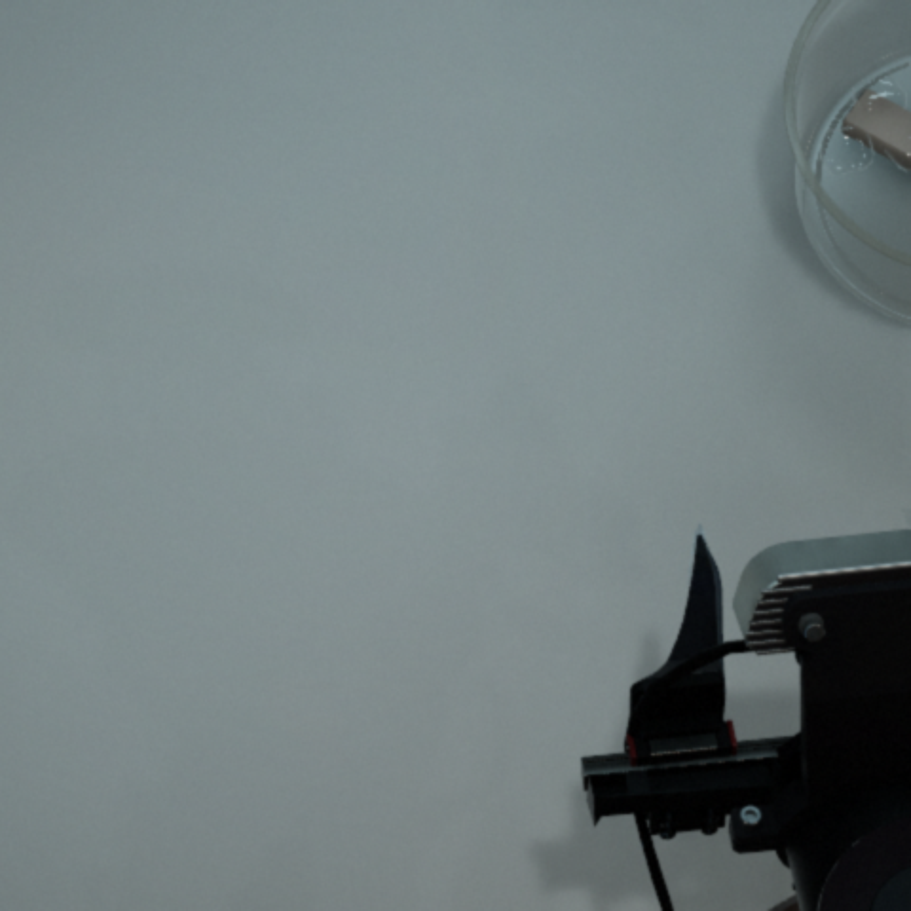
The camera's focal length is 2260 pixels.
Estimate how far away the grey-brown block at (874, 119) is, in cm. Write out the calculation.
Actual span ~ 2.3 cm
Edges: (854, 105), (899, 136)
Apparent span = sqrt((899 - 854)**2 + (136 - 105)**2) = 55 px
Distance from the camera = focal length * actual span / apparent span = 2260 * 2.3 / 55 = 94.5 cm
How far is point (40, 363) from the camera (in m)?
0.977
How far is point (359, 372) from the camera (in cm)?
95.2
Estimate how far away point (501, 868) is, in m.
0.875
